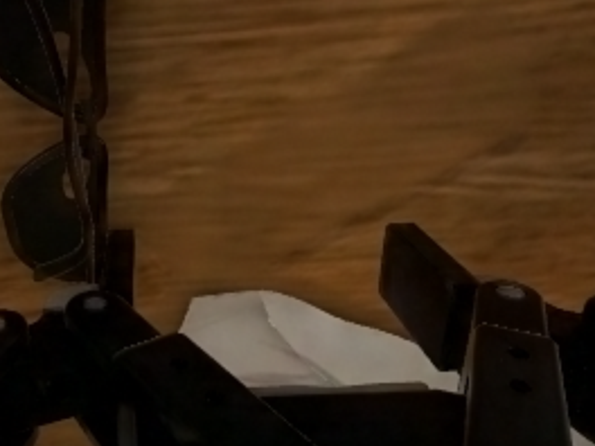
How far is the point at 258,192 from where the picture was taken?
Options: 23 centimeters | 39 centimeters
23 centimeters
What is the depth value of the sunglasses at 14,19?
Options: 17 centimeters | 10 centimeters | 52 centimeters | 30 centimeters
17 centimeters
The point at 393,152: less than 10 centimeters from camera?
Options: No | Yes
No
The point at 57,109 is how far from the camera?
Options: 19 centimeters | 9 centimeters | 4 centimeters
19 centimeters
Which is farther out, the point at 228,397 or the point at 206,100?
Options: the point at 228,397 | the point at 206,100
the point at 206,100
